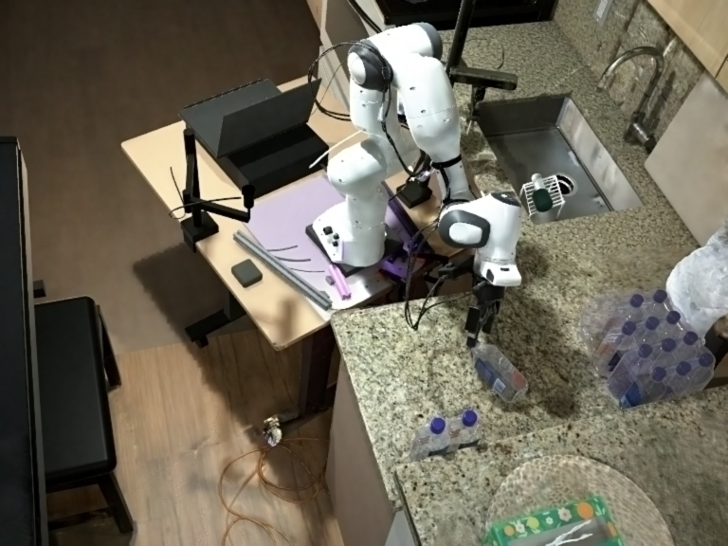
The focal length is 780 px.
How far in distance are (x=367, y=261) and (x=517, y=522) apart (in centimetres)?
90.0

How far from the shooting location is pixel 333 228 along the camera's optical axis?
2.153 meters

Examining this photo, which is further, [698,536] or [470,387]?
[470,387]

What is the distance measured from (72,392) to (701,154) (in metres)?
1.886

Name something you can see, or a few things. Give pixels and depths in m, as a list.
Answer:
- water bottle (496,371): 1.843 m
- laptop (245,111): 2.171 m
- dark green cylinder (542,194): 2.294 m

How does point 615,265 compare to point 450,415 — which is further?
point 615,265

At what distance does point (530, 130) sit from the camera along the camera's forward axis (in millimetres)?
2725

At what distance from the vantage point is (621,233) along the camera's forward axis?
7.386ft

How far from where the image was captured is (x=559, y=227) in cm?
224.3

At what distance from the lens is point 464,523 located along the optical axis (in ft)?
5.069

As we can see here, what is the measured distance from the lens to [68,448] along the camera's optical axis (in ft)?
6.807

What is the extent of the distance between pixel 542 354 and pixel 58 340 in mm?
1373

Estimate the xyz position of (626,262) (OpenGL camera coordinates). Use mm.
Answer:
(731, 30, -2184)

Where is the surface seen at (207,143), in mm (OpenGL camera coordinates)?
(-466, 384, -2326)

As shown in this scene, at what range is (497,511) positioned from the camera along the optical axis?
1.561m

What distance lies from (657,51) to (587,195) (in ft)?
1.669

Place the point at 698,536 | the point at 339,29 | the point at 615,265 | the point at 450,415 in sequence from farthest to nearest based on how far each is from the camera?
the point at 339,29, the point at 615,265, the point at 450,415, the point at 698,536

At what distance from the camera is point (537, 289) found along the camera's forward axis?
82.26 inches
